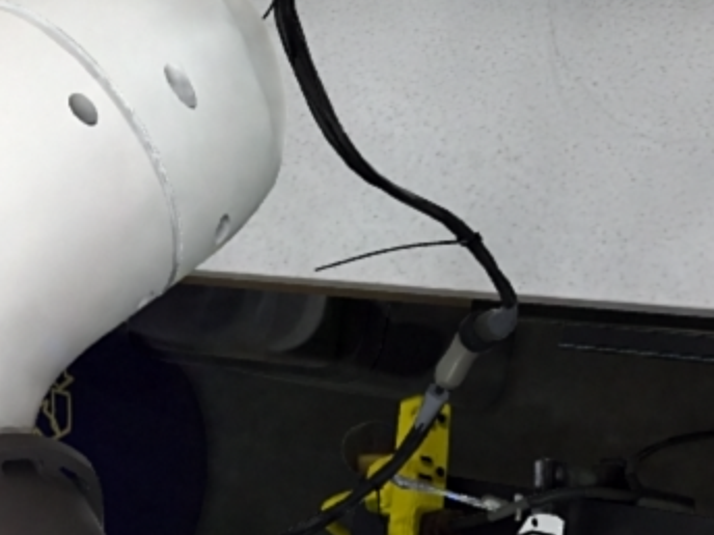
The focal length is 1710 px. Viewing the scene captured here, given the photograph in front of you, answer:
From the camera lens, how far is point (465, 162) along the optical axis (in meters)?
1.175

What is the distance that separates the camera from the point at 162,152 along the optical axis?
504mm

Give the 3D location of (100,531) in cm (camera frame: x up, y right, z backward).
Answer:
(-7.5, -7.3, -48.6)

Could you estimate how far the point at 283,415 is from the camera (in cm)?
231.6

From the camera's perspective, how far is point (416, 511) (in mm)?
1175

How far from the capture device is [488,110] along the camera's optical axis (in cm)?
117.5

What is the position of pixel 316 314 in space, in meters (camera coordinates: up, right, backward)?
(-0.061, -0.053, -2.251)

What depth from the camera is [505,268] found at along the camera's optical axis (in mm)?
1136

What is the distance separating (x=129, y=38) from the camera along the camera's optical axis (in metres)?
0.506

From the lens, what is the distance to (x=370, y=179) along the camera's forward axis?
706mm

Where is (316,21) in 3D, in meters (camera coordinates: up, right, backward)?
(0.186, -0.031, -1.286)

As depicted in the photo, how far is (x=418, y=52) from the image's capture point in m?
1.223

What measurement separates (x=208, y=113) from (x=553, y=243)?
0.630 meters
